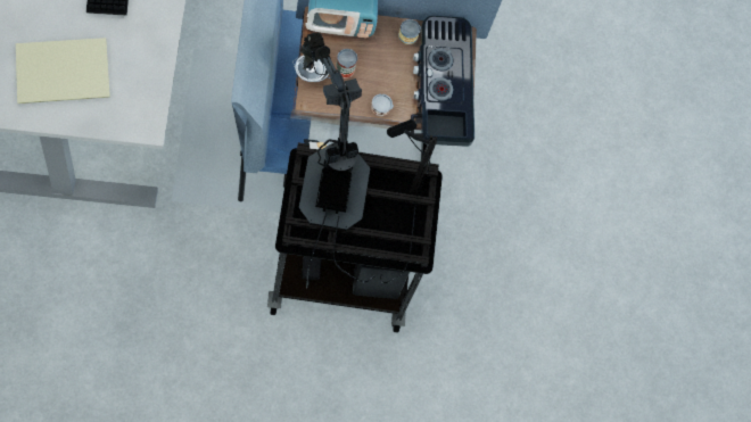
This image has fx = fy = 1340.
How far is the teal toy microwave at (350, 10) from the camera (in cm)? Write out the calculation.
Physical size ~ 22.4 cm
Edge pixels: (308, 6), (377, 14)
Apparent size = sqrt((377 - 308)**2 + (14 - 6)**2) = 69 px
Distance from the camera = focal length * physical size / apparent size = 1340 * 22.4 / 69 = 435.0 cm
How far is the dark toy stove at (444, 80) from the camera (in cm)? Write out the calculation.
Physical size ~ 18.0 cm
Edge pixels: (418, 79), (473, 82)
Apparent size = sqrt((473 - 418)**2 + (82 - 79)**2) = 55 px
Distance from the camera = focal length * physical size / apparent size = 1340 * 18.0 / 55 = 438.5 cm
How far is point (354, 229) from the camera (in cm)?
420.3
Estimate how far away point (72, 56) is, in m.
4.269
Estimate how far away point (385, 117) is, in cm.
435.5
